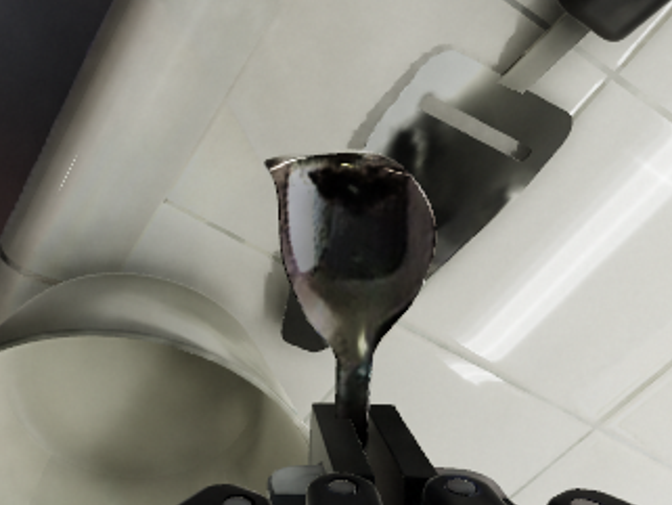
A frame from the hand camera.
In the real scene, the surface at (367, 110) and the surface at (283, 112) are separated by 2.7 centimetres, point to point.
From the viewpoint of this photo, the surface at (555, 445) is 33.8 centimetres away.
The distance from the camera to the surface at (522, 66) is 24.3 centimetres.
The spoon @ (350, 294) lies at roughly 15.9 centimetres from the camera.
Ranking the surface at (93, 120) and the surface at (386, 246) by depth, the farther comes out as the surface at (93, 120).
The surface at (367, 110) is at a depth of 24.7 centimetres.
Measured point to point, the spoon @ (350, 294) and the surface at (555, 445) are 21.6 centimetres apart.
